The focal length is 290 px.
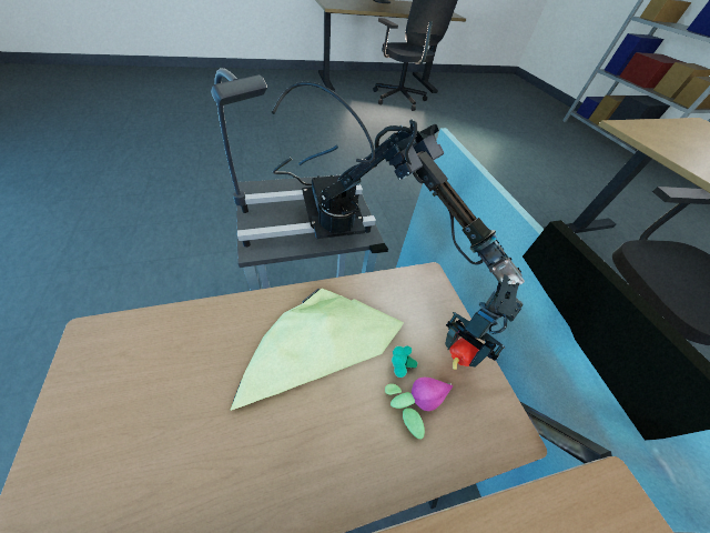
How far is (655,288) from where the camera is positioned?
109.5 centimetres

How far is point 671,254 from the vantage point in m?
1.233

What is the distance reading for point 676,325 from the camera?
3.375 ft

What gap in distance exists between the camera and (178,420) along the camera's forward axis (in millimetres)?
465

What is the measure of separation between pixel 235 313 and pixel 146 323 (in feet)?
0.539

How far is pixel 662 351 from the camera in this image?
1.490ft

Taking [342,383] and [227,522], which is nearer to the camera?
[227,522]

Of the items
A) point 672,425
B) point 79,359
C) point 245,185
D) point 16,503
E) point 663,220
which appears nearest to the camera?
point 16,503

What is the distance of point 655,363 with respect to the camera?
0.466m

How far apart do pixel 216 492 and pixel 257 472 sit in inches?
2.27

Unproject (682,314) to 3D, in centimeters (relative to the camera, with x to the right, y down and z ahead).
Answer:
(116.7, 17.2, 102.4)

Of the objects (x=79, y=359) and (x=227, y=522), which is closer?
(x=227, y=522)

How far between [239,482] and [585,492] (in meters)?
0.468

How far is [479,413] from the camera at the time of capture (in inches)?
20.29

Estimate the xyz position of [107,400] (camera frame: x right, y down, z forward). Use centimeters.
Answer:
(-40.8, 22.0, 47.3)

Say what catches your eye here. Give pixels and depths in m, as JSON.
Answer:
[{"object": "yellow green cloth", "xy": [293, 352], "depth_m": 0.535}, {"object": "green broccoli toy", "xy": [404, 352], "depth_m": 0.541}, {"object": "purple plush turnip", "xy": [425, 394], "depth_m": 0.486}]

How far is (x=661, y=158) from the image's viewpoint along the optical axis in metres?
1.279

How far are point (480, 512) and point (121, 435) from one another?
1.713 ft
